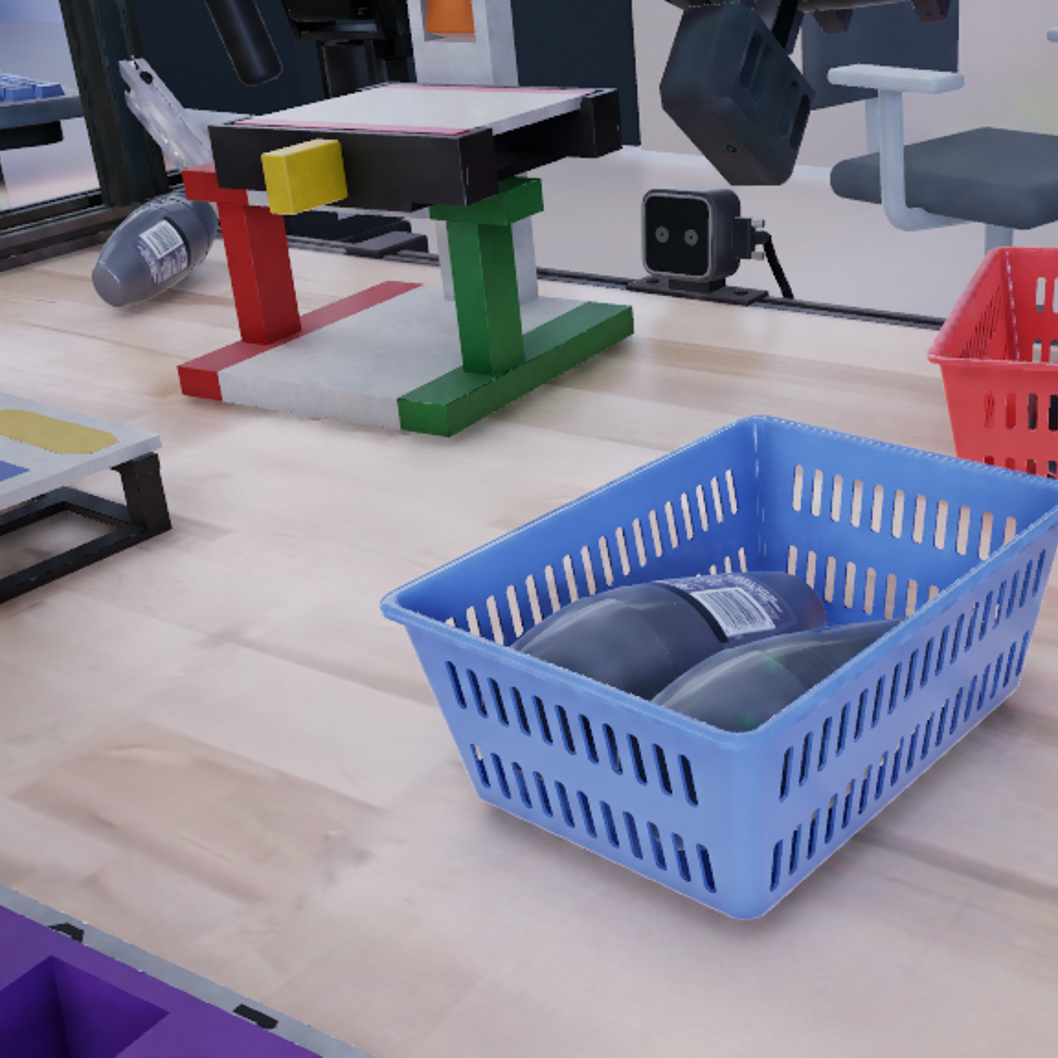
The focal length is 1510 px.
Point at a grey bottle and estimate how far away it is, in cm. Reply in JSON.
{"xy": [136, 265], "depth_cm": 82.5}
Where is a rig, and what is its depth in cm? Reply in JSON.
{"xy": [471, 371], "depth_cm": 65.0}
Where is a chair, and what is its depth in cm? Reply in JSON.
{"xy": [998, 197], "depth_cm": 250.9}
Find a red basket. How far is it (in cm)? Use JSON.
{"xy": [978, 382], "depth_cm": 50.3}
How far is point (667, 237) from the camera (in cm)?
78.7
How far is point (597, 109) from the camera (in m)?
0.63
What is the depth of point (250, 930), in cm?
34.4
